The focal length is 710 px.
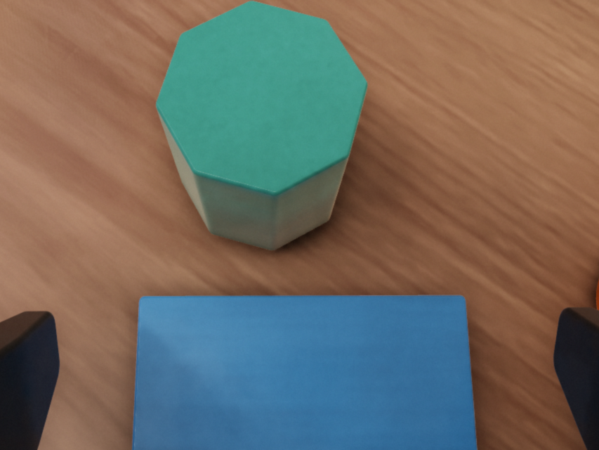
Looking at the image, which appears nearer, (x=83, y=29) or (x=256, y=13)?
(x=256, y=13)

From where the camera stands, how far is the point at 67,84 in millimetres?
168

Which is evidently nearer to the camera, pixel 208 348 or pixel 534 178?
pixel 208 348

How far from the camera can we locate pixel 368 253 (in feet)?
0.526

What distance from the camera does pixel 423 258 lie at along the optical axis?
16.1cm

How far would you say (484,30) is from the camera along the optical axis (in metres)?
0.177

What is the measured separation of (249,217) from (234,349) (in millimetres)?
26

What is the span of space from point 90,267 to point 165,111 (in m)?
0.050

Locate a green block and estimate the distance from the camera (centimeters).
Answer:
(267, 74), 12.6 centimeters

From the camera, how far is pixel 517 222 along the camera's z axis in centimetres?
16.4

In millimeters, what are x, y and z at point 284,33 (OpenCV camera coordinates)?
(-3, -34, 128)

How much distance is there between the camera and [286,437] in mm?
122

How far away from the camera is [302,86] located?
12.5cm

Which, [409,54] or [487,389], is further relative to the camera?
[409,54]

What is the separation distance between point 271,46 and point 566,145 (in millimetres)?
81

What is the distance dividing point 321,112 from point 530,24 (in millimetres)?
82

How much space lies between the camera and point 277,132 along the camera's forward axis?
12.3cm

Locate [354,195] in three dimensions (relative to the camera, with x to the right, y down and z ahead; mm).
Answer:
(13, -7, 164)
